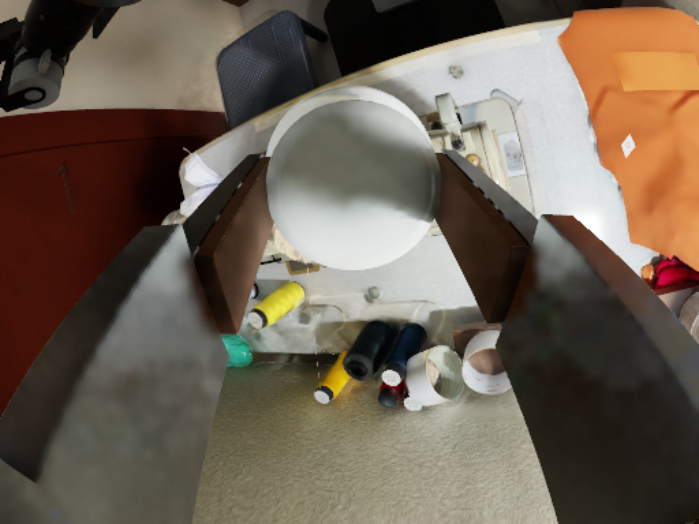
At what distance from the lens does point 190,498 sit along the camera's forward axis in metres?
0.03

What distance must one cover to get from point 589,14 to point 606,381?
21.47 inches

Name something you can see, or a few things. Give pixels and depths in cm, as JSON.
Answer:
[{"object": "white tape core", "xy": [447, 369], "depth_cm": 47.7}, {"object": "orange fabric strip", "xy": [650, 74], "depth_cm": 26.1}, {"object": "navy thread cone", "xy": [393, 363], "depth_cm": 45.5}, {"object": "black thread cone", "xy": [363, 359], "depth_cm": 48.8}]

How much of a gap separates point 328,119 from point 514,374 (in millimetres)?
60

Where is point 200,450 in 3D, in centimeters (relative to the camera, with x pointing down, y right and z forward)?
(2.5, -2.0, 3.5)

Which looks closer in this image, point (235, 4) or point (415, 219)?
point (415, 219)

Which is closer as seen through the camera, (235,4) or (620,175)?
(620,175)

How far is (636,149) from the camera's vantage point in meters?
0.30

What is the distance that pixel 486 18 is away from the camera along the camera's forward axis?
677 mm

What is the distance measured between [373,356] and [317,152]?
45.9 centimetres

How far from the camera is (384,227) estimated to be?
0.252ft

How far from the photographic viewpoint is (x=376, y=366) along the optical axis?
0.49 metres

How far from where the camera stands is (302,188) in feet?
0.24

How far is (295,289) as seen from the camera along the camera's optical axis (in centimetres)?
60.2

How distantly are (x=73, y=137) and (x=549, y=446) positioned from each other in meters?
1.03

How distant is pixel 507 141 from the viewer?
1.322 ft

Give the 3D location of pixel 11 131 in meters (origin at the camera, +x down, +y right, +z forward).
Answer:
(-0.321, -0.831, 0.440)

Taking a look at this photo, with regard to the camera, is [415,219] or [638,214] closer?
[415,219]
